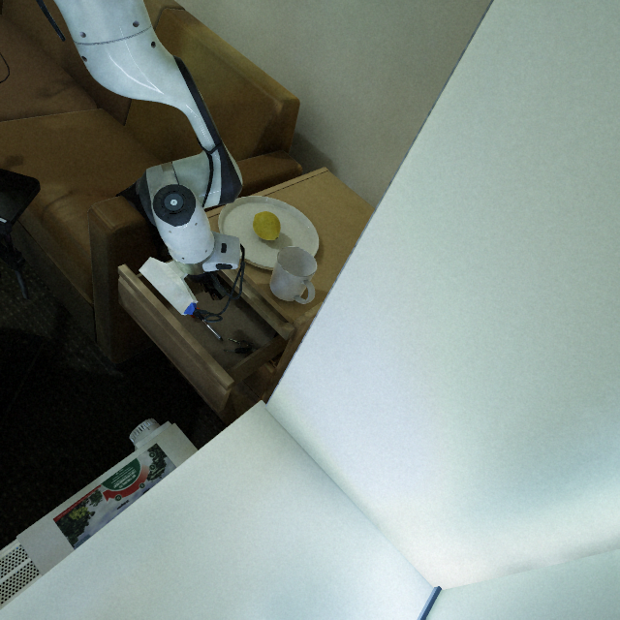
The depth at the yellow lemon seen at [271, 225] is 1.065 metres.
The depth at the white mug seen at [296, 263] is 1.019 metres.
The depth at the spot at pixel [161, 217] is 0.701 metres.
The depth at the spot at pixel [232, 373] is 0.963 metres.
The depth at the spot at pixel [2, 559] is 0.683 metres.
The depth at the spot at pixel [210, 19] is 1.698 metres.
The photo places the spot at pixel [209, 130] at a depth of 0.727 metres.
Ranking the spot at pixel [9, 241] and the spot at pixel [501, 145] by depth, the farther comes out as the spot at pixel [9, 241].
